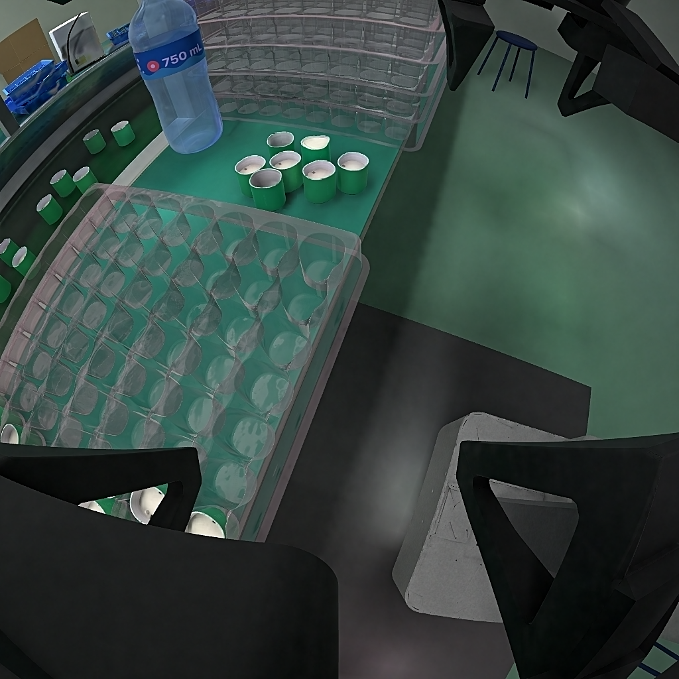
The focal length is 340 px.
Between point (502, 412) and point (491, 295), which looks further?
point (491, 295)

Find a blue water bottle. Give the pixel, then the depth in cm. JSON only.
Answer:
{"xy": [154, 38], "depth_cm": 19.5}

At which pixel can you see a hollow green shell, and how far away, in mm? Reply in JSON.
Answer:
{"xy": [272, 188], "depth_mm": 279}

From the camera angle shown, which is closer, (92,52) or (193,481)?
(193,481)

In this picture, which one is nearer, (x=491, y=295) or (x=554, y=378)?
(x=554, y=378)

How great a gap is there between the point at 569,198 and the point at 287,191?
175.6 cm

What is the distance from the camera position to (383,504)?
2.866 ft

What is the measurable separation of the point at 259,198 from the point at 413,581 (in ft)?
2.52

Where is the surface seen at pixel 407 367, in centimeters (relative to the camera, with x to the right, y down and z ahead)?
(21.1, 8.7, 103.0)

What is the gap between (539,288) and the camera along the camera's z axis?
3.798 feet

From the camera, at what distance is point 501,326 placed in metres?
1.09

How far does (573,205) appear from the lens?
1362 millimetres

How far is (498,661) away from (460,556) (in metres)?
0.60

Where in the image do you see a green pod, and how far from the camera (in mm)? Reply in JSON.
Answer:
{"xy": [318, 174], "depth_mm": 297}

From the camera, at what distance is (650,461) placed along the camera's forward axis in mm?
31

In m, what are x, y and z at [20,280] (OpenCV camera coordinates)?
(-0.424, -0.078, 0.302)

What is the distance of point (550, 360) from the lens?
3.431ft

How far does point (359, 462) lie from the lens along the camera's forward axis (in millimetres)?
921

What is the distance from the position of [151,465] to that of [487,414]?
793 mm

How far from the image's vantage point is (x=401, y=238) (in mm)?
1228
